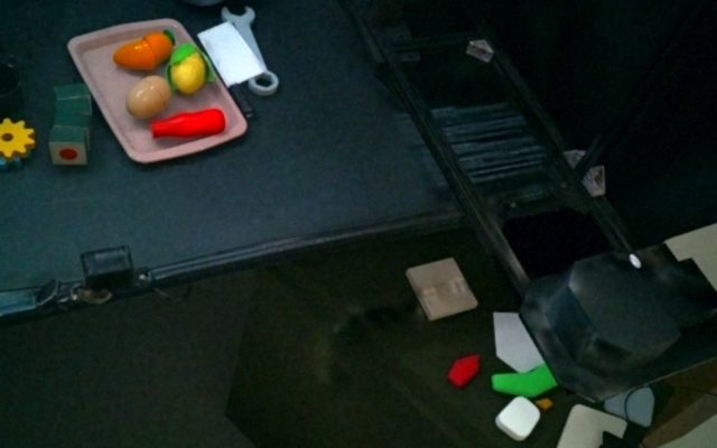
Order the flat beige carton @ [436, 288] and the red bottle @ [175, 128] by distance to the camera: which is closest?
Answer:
The red bottle
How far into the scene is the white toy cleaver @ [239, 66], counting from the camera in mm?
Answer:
Roughly 998 millimeters
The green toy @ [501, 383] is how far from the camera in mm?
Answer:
Roughly 989 millimeters
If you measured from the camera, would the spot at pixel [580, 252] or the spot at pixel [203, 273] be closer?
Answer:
The spot at pixel [203, 273]
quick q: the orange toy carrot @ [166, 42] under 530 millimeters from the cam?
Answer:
No
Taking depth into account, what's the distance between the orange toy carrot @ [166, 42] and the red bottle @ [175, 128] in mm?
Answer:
Roughly 136 millimeters
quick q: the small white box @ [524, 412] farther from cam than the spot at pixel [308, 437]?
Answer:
No
